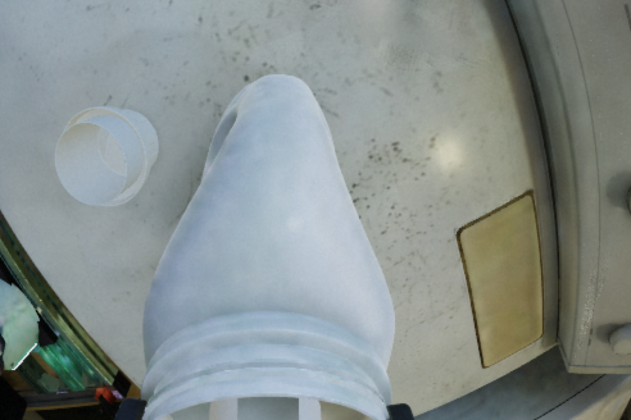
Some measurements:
[INFO] end-effector offset to the white cap located at (100, 144) (mm; count left and up and forward as positive): +147, +45, +201
[INFO] Euclidean distance to the yellowish rectangular panel located at (504, 300) from fingertips (mm): 342
